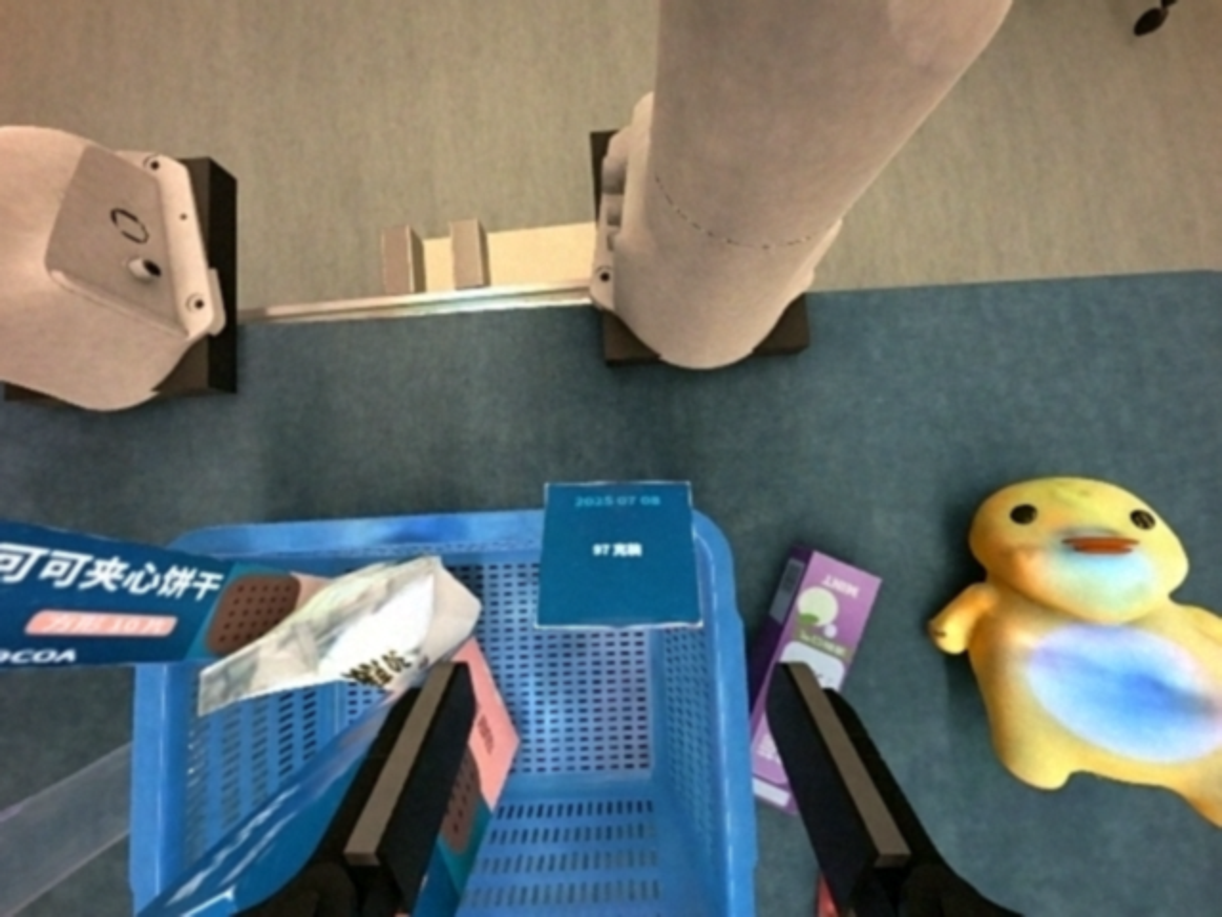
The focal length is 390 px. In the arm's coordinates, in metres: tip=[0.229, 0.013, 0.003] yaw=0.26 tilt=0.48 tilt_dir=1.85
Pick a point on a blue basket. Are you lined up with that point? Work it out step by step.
Blue basket: at (688, 864)
Spot straight below the gripper: (619, 626)
Gap right in the image ≈ 0.046 m
Gap up in the image ≈ -0.196 m
Image right, in the arm's axes = (cos(yaw), sin(yaw)) = (cos(0.26), sin(0.26)) = (0.966, 0.257)
Image up, in the arm's axes = (-sin(yaw), cos(yaw)) = (-0.257, 0.966)
Move = gap right · image right + gap up · image up = 0.046 · (0.966, 0.257) + (-0.196) · (-0.257, 0.966) = (0.095, -0.178) m
Target = tip + move = (0.229, 0.013) + (0.095, -0.178) = (0.324, -0.165) m
Length of the move = √(0.095² + (-0.178)²) = 0.202 m
Lined up (within 0.02 m)? 0.202 ≥ 0.02, so no
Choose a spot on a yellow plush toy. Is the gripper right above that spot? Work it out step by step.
Yellow plush toy: at (1140, 669)
Spot straight below the gripper: (619, 626)
Gap right in the image ≈ 0.298 m
Gap up in the image ≈ -0.055 m
Image right, in the arm's axes = (cos(yaw), sin(yaw)) = (cos(0.26), sin(0.26)) = (0.966, 0.257)
Image up, in the arm's axes = (-sin(yaw), cos(yaw)) = (-0.257, 0.966)
Move = gap right · image right + gap up · image up = 0.298 · (0.966, 0.257) + (-0.055) · (-0.257, 0.966) = (0.302, 0.023) m
Target = tip + move = (0.229, 0.013) + (0.302, 0.023) = (0.531, 0.036) m
Length of the move = √(0.302² + 0.023²) = 0.303 m
Lined up (within 0.02 m)? 0.303 ≥ 0.02, so no
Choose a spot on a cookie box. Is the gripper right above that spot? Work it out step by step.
Cookie box: at (638, 539)
Spot straight below the gripper: (619, 626)
Gap right in the image ≈ 0.007 m
Gap up in the image ≈ 0.031 m
Image right, in the arm's axes = (cos(yaw), sin(yaw)) = (cos(0.26), sin(0.26)) = (0.966, 0.257)
Image up, in the arm's axes = (-sin(yaw), cos(yaw)) = (-0.257, 0.966)
Move = gap right · image right + gap up · image up = 0.007 · (0.966, 0.257) + 0.031 · (-0.257, 0.966) = (-0.001, 0.032) m
Target = tip + move = (0.229, 0.013) + (-0.001, 0.032) = (0.228, 0.045) m
Length of the move = √((-0.001)² + 0.032²) = 0.032 m
Lined up (within 0.02 m)? 0.032 ≥ 0.02, so no
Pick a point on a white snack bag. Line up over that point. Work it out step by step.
White snack bag: at (354, 644)
Spot straight below the gripper: (619, 626)
Gap right in the image ≈ -0.147 m
Gap up in the image ≈ -0.038 m
Image right, in the arm's axes = (cos(yaw), sin(yaw)) = (cos(0.26), sin(0.26)) = (0.966, 0.257)
Image up, in the arm's axes = (-sin(yaw), cos(yaw)) = (-0.257, 0.966)
Move = gap right · image right + gap up · image up = -0.147 · (0.966, 0.257) + (-0.038) · (-0.257, 0.966) = (-0.132, -0.074) m
Target = tip + move = (0.229, 0.013) + (-0.132, -0.074) = (0.097, -0.061) m
Length of the move = √((-0.132)² + (-0.074)²) = 0.151 m
Lined up to begin with (within 0.02 m)? 0.151 ≥ 0.02, so no
